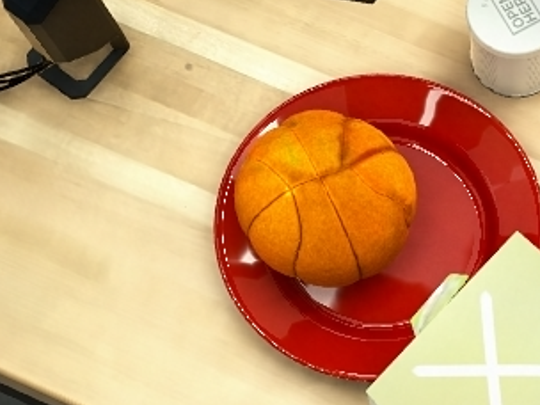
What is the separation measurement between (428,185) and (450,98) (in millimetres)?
72

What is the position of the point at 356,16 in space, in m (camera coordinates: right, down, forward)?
(0.071, -0.153, 2.086)

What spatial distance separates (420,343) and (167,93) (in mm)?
380

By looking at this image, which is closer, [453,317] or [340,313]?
[453,317]

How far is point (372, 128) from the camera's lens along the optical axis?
6.423 feet

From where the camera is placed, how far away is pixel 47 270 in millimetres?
2028

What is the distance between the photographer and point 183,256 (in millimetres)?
2022

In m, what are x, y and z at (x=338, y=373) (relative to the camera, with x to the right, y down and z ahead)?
(0.053, 0.132, 1.947)

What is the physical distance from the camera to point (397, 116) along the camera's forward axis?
203.3 cm

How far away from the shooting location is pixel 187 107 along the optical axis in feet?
6.790

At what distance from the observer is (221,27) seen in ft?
6.868

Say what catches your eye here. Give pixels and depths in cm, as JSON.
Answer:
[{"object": "orange pumpkin", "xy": [334, 228], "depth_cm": 191.1}]

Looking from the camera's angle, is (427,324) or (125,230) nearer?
(427,324)

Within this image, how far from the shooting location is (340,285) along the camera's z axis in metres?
1.958

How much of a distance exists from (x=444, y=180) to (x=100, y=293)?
28.9 centimetres

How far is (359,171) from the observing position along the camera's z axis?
192.1 cm

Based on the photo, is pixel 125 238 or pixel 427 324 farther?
pixel 125 238

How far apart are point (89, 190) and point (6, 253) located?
0.274 feet
